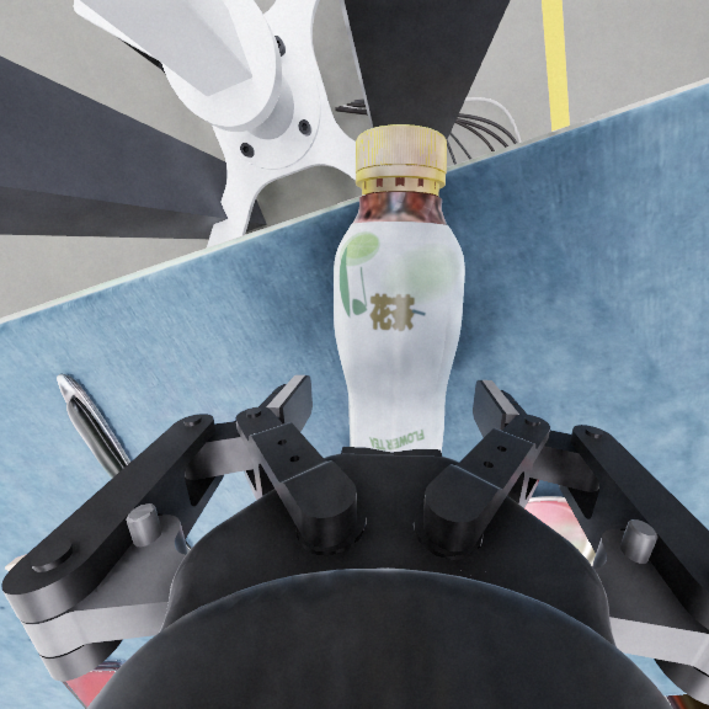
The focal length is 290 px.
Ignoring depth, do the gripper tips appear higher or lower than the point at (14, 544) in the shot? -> The gripper tips are higher in the shot.
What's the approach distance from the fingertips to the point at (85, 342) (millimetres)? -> 40 millimetres forward.
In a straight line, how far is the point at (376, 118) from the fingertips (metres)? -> The point at (376, 118) is 0.412 metres away.
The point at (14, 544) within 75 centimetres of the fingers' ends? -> yes
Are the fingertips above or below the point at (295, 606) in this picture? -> The fingertips appear above the point at (295, 606) in the picture.
